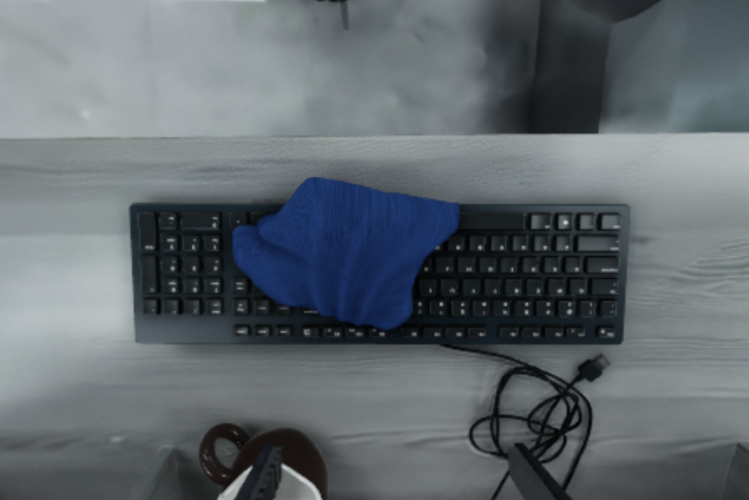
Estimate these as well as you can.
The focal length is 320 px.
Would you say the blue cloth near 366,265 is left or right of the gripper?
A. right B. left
B
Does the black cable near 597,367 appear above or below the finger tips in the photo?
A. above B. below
A
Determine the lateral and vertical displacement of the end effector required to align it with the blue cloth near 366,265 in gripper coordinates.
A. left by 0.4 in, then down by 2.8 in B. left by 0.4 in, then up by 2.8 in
B
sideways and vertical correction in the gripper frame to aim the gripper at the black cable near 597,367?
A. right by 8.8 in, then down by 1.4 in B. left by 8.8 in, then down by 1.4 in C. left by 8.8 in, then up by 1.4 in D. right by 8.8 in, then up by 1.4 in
A
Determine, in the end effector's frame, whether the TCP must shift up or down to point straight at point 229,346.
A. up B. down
B
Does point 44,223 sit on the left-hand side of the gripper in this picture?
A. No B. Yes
B
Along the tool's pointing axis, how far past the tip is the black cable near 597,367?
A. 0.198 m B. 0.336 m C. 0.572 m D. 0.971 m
A
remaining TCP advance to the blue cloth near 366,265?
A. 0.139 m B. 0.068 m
A
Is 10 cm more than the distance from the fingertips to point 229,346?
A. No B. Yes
A
